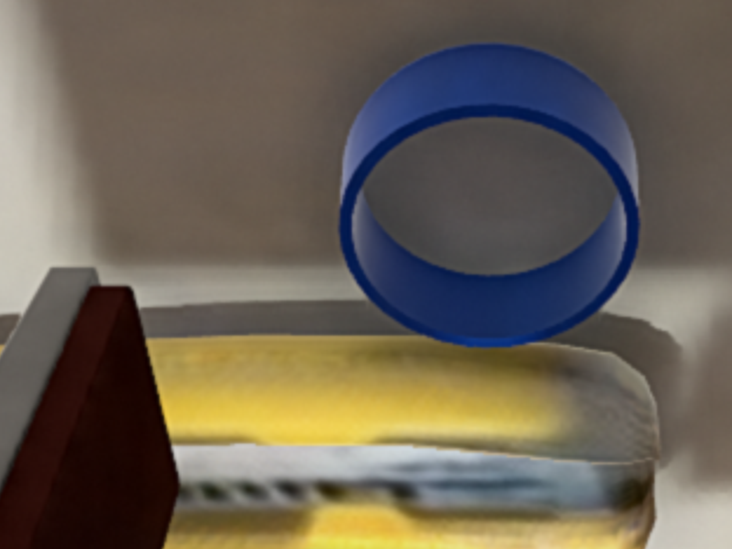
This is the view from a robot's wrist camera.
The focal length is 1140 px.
The z-distance from the camera to point 263,453 is 14.5 cm.
In camera coordinates, the blue plastic ring near 458,294 has a depth of 13.5 cm.
A string stretched from the blue plastic ring near 458,294 to point 444,301 would measure 0.3 cm.
Relative to the camera, point 52,517 sits at a depth of 7.4 cm.
In this photo, of point 282,486 and point 500,48, the one closer to the camera is point 500,48.
By my estimate, point 444,301 is 13.4 cm from the camera.
The depth of point 444,355 is 13.4 cm.
Along the camera's viewing axis, point 367,514 is 15.0 cm out.
